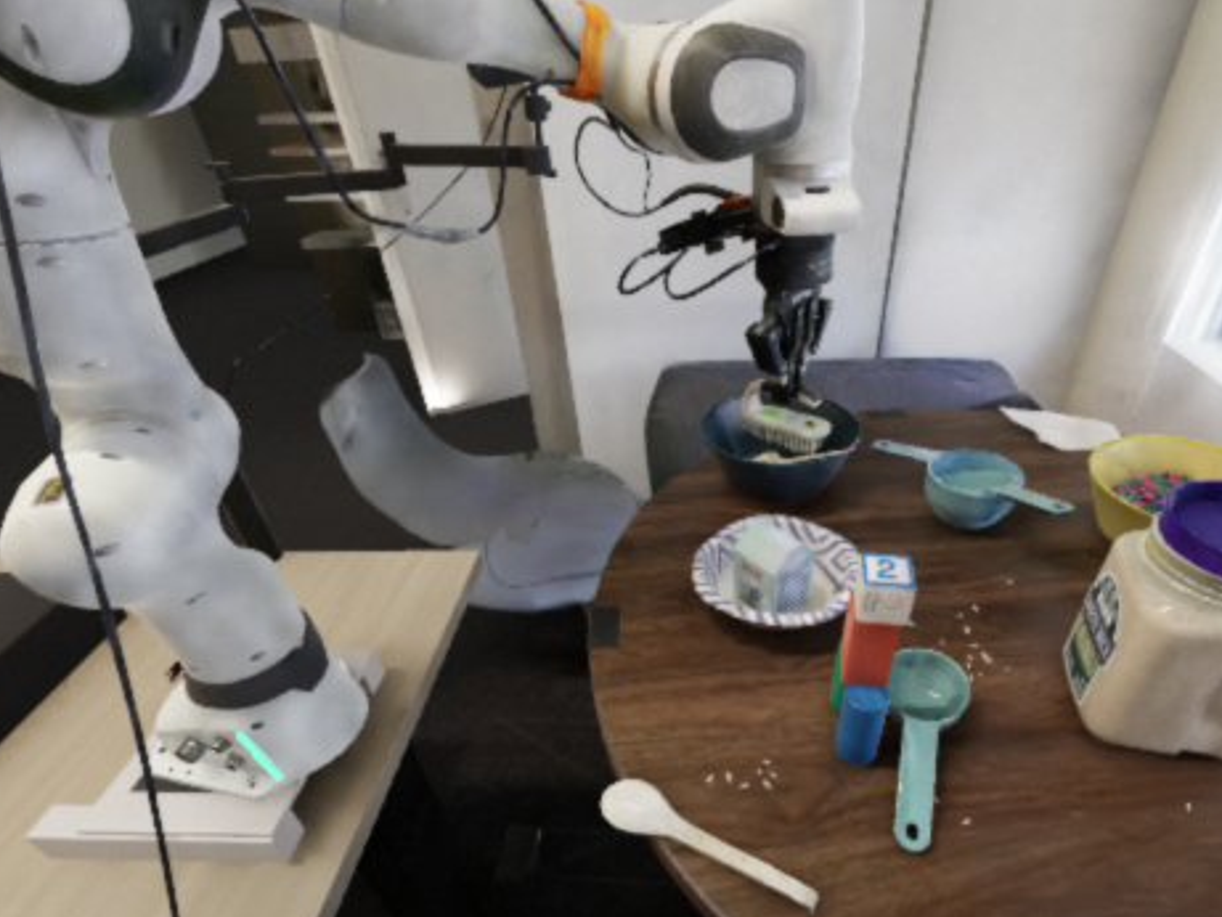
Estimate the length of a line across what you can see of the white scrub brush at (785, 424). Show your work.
Actual size: about 10.0 cm
Edge pixels: (744, 396), (816, 445)
Size in pixels = sqrt((816 - 744)^2 + (445 - 396)^2) = 87 px
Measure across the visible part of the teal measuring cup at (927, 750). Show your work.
Actual size: about 14.1 cm
Edge pixels: (927, 649), (927, 842)
Size in pixels = 842 - 649 = 193 px
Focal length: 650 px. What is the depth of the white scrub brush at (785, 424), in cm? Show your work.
Distance = focal length * actual size / size in pixels = 650 * 10.0 / 87 = 74.7 cm
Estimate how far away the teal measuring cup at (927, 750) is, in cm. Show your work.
Distance = focal length * actual size / size in pixels = 650 * 14.1 / 193 = 47.5 cm
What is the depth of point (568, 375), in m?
2.117
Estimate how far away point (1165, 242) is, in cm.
155.5
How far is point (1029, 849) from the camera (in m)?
0.409
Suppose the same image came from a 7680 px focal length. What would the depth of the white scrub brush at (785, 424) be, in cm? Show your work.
Distance = focal length * actual size / size in pixels = 7680 * 10.0 / 87 = 882.8 cm
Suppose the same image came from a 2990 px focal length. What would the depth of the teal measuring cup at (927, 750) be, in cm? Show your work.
Distance = focal length * actual size / size in pixels = 2990 * 14.1 / 193 = 218.4 cm
